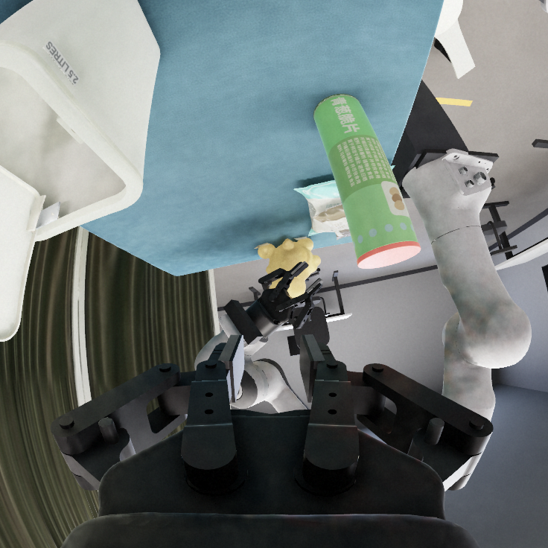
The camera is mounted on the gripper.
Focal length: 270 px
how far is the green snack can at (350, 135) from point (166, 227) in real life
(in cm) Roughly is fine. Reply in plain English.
distance from point (166, 227) to the green snack can at (350, 135) is roughly 42cm

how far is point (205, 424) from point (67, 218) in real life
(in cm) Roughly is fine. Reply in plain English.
distance from point (67, 218) to point (205, 424) is roughly 18cm

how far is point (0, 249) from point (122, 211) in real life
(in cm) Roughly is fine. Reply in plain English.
distance from point (122, 211) to point (0, 249) is roughly 34cm

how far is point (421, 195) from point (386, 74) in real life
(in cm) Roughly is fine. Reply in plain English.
distance from point (386, 74) to point (421, 195) is roughly 27cm

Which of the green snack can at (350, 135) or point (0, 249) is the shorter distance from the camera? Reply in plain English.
Comparing how far the green snack can at (350, 135) and point (0, 249) are from the camera, the nearer is point (0, 249).

